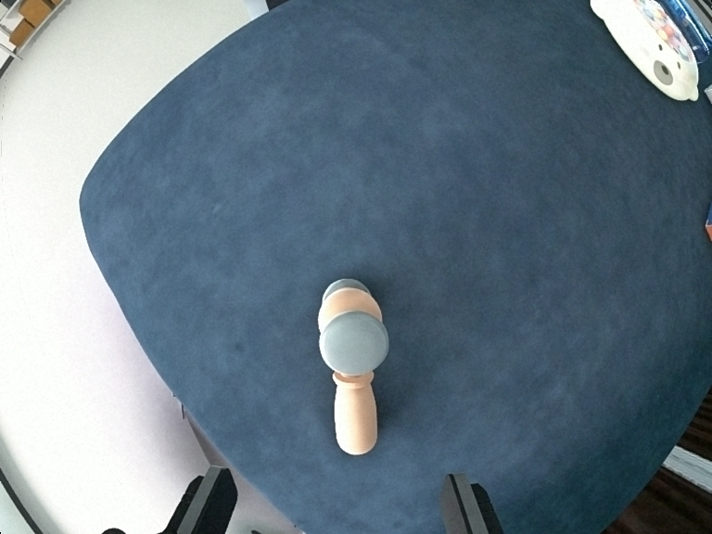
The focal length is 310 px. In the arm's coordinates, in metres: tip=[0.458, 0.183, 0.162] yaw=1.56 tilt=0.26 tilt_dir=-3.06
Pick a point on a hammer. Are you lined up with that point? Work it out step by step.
Hammer: pixel (354, 345)
Spot straight below the gripper: (346, 415)
Offset right in the image ~ 0.006 m
Offset up in the image ~ 0.053 m
Image right, in the arm's axes = (cos(yaw), sin(yaw)) = (cos(1.56), sin(1.56)) = (0.011, 1.000)
Image up, in the arm's axes = (-sin(yaw), cos(yaw)) = (-1.000, 0.011)
Move = offset right * image right + offset up * image up = 0.006 * (0.011, 1.000) + 0.053 * (-1.000, 0.011) = (-0.053, 0.007) m
New position = tip + move = (0.458, 0.183) + (-0.053, 0.007) = (0.405, 0.190) m
Length of the move = sqrt((-0.053)**2 + 0.007**2) = 0.053 m
Lined up (within 0.02 m)? 0.053 >= 0.02, so no
